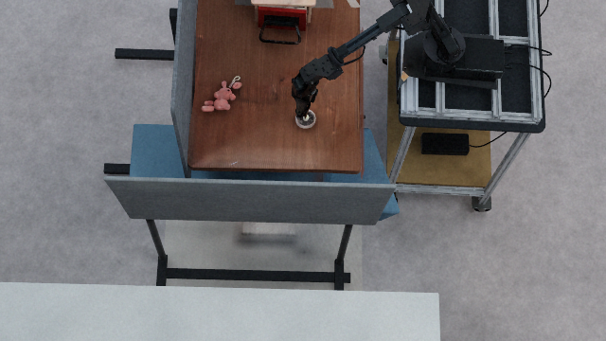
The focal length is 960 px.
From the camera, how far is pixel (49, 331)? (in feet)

6.8ft.

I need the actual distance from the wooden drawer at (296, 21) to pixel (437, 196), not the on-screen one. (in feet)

2.9ft.

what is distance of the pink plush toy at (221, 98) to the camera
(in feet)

7.6ft.

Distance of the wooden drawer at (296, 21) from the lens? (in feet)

7.7ft.

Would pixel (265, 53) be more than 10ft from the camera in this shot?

No.

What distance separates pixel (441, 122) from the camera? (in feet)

7.7ft.

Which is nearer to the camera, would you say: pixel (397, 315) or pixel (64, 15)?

Pixel (397, 315).

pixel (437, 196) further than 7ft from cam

Yes.

